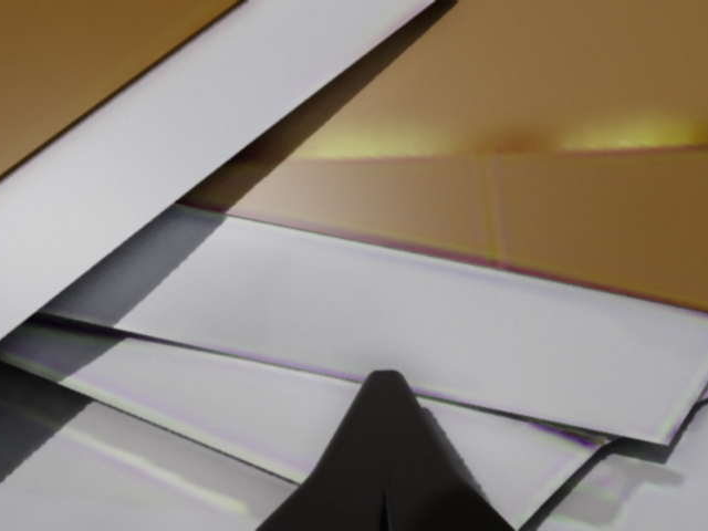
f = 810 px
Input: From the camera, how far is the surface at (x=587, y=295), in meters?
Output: 0.129
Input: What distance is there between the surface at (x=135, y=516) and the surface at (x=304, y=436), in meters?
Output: 0.034
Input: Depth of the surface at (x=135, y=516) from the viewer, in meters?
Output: 0.137
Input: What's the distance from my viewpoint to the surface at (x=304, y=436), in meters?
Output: 0.129
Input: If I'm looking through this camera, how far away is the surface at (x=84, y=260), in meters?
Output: 0.121
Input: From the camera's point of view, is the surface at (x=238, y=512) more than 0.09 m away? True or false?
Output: True.
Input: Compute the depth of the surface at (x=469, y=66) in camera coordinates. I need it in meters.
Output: 0.136
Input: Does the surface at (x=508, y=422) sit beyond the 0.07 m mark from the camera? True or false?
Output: True.
